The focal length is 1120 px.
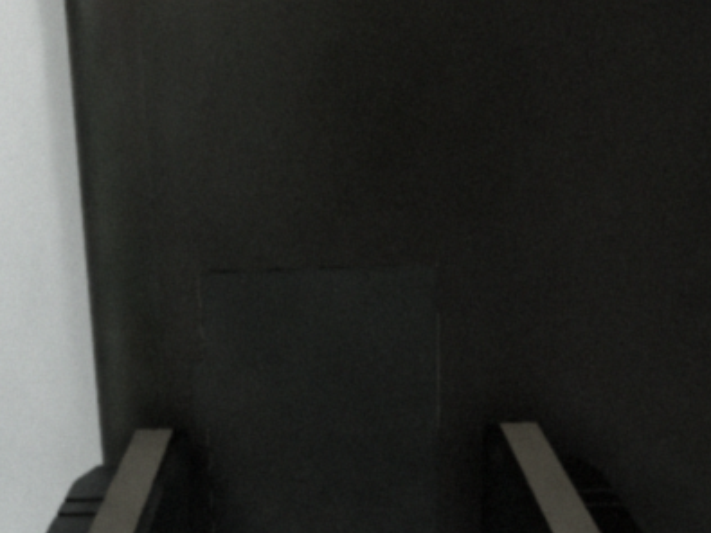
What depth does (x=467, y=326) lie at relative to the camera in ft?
0.501

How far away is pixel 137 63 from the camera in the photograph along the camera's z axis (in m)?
0.143

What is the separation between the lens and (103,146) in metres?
0.147

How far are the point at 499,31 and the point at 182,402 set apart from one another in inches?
2.57

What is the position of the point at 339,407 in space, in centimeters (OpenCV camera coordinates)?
(-0.2, 2.0, 15.4)

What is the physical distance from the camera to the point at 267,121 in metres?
0.145

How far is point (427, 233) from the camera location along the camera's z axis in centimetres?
14.9

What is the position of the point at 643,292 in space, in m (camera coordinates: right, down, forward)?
(0.039, 0.004, 0.153)

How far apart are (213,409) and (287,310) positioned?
1.7 centimetres

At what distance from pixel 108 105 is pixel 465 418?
0.064 m

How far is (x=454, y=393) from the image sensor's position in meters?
0.155

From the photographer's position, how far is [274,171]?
5.78 inches

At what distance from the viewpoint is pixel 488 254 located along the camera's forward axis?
0.494 feet

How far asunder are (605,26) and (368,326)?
50 mm

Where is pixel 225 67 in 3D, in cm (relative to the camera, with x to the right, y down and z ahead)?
(-1.7, -2.6, 14.3)

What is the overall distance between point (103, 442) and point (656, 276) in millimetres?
81

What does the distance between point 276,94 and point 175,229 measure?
0.073ft

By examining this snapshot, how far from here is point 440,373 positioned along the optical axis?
15.4 centimetres
